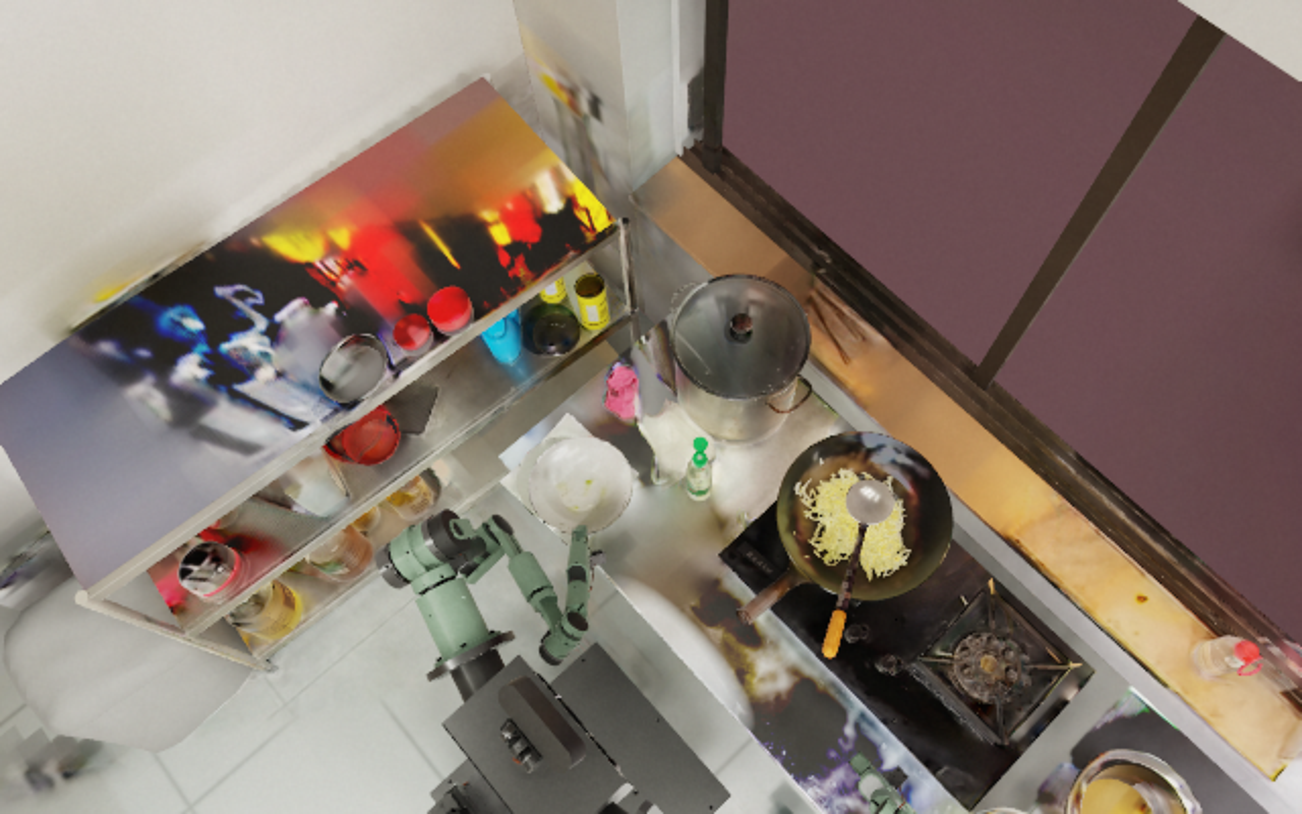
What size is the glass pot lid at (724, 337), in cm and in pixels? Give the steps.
Actual size: about 31.6 cm
Opposite edges: (669, 337), (811, 337)
Apparent size = 811 - 669 = 142 px
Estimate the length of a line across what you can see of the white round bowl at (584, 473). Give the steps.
Actual size: about 24.3 cm
Opposite edges: (528, 486), (632, 486)
Apparent size = 632 - 528 = 104 px
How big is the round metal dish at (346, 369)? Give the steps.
Actual size: about 17.2 cm
Opposite edges: (325, 396), (380, 342)
Apparent size = sqrt((380 - 325)^2 + (396 - 342)^2) = 77 px
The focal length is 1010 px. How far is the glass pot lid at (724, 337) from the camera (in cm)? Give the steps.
Depth = focal length * actual size / apparent size = 1010 * 31.6 / 142 = 224.8 cm
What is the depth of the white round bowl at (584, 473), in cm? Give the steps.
Depth = focal length * actual size / apparent size = 1010 * 24.3 / 104 = 236.0 cm
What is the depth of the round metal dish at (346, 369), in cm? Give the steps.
Depth = focal length * actual size / apparent size = 1010 * 17.2 / 77 = 225.6 cm
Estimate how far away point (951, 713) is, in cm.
215.7
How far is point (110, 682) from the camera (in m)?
2.627
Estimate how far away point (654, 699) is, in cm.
305.1
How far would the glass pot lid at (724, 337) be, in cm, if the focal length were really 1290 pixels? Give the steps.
Depth = focal length * actual size / apparent size = 1290 * 31.6 / 142 = 287.1 cm
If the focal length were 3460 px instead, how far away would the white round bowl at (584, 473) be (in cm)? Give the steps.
Depth = focal length * actual size / apparent size = 3460 * 24.3 / 104 = 808.4 cm
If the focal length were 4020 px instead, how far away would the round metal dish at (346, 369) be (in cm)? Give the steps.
Depth = focal length * actual size / apparent size = 4020 * 17.2 / 77 = 898.0 cm
